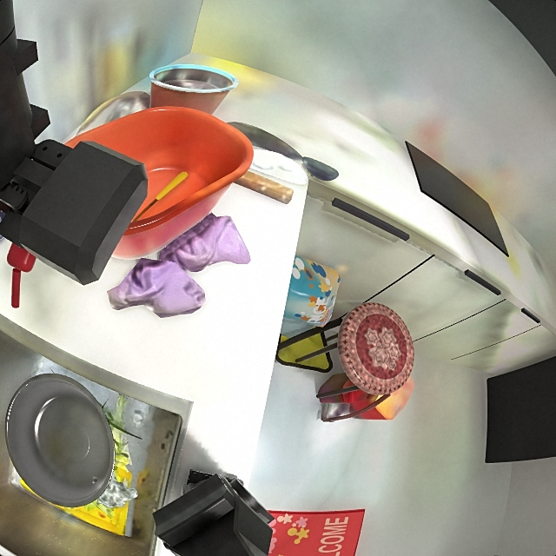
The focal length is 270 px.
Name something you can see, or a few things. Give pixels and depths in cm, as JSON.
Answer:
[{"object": "red utensil", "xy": [15, 258], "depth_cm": 13.1}, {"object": "grey metal bowl", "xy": [71, 437], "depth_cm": 33.3}, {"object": "dark grey utensil", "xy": [253, 132], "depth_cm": 56.6}, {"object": "purple cloth", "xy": [211, 236], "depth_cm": 38.8}, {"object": "red stool", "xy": [380, 359], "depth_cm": 77.4}]

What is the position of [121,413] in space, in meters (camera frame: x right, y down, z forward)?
(-0.290, 0.251, 0.398)

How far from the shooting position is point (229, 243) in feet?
1.326

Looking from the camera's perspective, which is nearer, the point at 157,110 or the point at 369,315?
the point at 157,110

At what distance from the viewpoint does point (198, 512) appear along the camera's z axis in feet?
0.394

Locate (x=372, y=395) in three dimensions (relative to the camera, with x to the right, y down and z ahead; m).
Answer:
(0.369, 0.461, 0.946)

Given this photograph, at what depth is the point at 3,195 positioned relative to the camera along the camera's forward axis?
0.077 meters

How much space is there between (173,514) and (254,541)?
62 millimetres

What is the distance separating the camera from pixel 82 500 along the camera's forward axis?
0.781 ft

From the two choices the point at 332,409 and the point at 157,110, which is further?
the point at 332,409

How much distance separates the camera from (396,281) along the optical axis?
819mm

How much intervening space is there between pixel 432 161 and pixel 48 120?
116.4 cm

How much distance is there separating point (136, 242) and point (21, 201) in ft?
0.646

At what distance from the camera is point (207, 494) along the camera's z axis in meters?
0.145

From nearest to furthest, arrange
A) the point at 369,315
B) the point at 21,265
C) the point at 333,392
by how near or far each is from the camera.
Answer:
the point at 21,265 → the point at 369,315 → the point at 333,392

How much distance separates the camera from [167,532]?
0.348 ft

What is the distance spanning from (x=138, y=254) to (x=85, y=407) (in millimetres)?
326

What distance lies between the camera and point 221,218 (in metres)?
0.416
